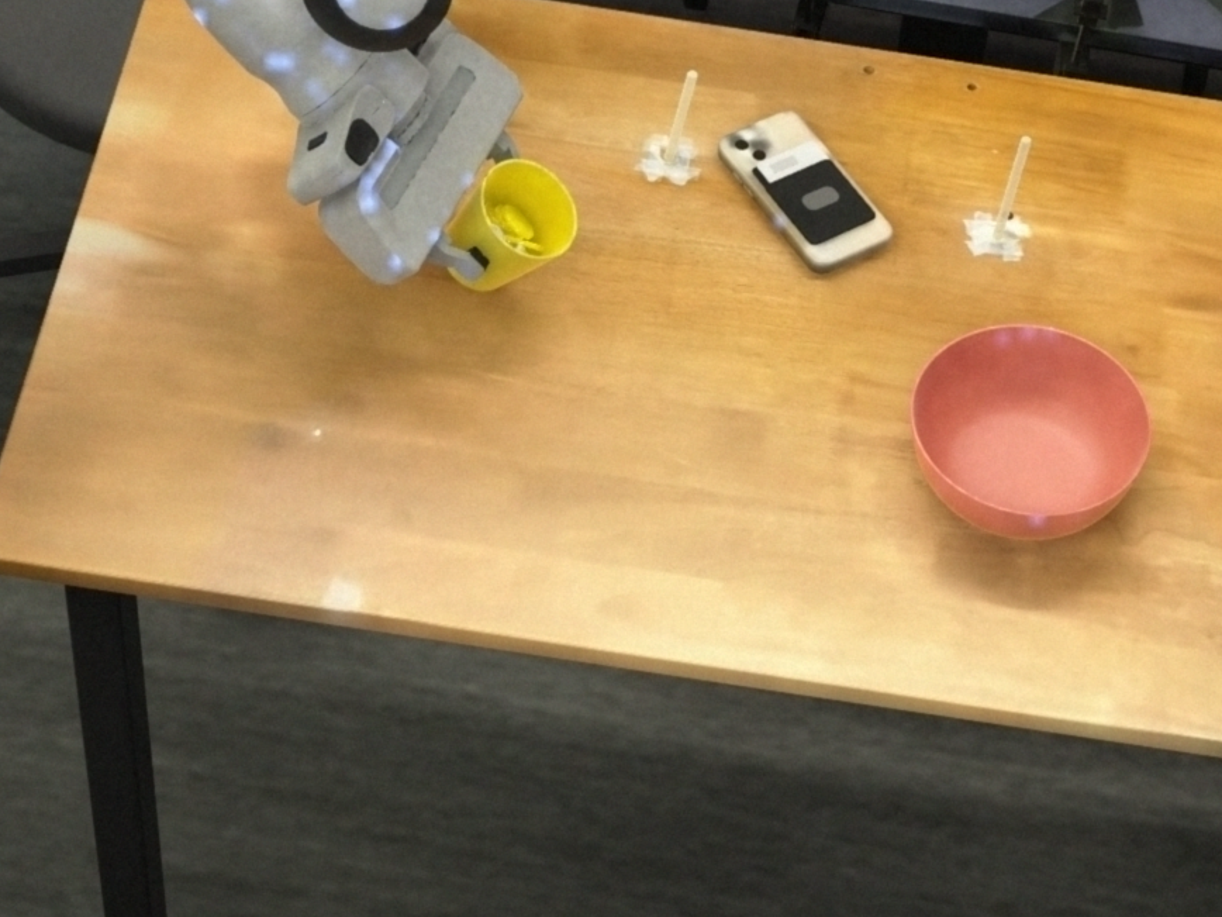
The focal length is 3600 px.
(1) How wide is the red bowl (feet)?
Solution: 0.6 feet
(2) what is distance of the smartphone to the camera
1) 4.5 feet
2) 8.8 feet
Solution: 2
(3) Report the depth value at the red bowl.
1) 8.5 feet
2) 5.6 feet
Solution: 1
